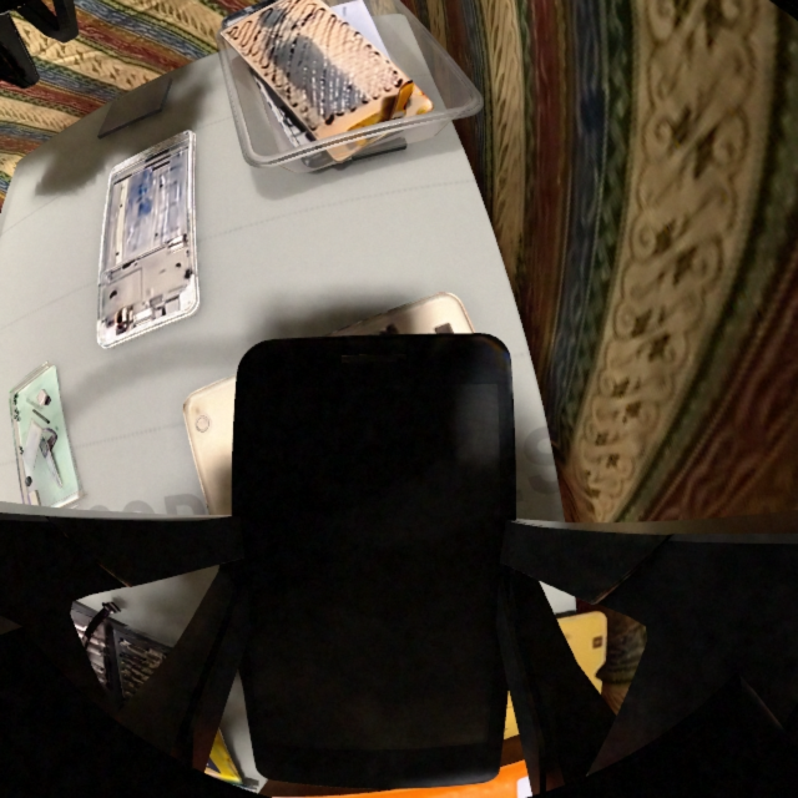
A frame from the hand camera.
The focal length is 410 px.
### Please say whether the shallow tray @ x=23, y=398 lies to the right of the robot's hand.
No

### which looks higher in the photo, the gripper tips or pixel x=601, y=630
The gripper tips

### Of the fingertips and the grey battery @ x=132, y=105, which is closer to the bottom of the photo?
The fingertips

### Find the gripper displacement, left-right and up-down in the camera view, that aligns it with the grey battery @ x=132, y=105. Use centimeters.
Left 19.7 cm, up 23.9 cm

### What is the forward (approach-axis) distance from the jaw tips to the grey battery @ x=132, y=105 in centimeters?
15.6 cm

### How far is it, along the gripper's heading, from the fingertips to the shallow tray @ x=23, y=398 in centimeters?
9.9 cm

